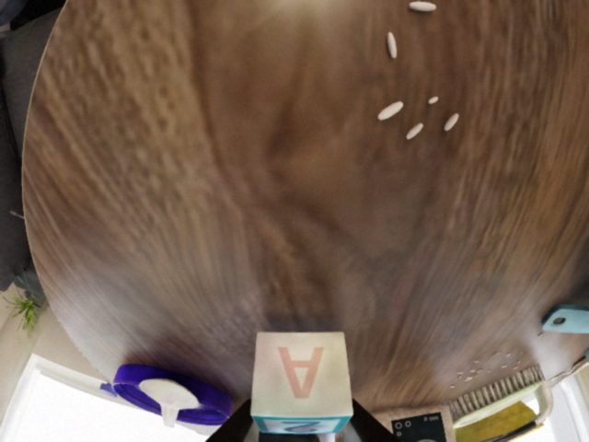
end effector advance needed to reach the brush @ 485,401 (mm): 73
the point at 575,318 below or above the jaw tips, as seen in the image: above
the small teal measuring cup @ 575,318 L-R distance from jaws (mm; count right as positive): 178
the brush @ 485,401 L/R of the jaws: right
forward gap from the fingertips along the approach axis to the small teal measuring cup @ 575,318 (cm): 2.2
